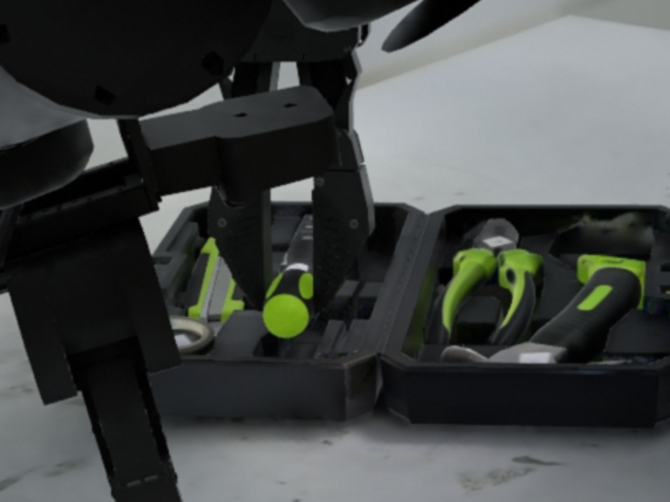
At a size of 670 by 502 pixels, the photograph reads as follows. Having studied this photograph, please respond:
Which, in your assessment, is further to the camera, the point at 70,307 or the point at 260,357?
the point at 260,357

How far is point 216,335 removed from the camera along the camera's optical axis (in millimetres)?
1084

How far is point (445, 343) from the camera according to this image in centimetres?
108.9

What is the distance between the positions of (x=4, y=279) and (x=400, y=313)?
1.242 feet

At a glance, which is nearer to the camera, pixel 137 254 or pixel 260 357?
pixel 137 254

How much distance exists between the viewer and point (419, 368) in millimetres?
1013

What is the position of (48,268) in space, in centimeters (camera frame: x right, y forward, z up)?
(-10.6, 73.9, -0.6)

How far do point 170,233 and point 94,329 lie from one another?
1.547 feet

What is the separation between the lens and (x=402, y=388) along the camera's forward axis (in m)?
1.020

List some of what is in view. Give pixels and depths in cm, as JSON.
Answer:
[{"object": "green handled pliers", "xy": [518, 269], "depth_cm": 114.3}]

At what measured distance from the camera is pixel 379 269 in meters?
1.220

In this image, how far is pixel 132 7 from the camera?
0.482m

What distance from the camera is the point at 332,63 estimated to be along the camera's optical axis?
1027 mm

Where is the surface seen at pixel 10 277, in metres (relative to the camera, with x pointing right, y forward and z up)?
(-0.120, 0.738, -0.010)

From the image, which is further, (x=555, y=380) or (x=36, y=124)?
(x=555, y=380)

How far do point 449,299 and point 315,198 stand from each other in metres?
0.129

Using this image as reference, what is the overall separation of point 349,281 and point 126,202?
406 mm

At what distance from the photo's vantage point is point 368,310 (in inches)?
44.54
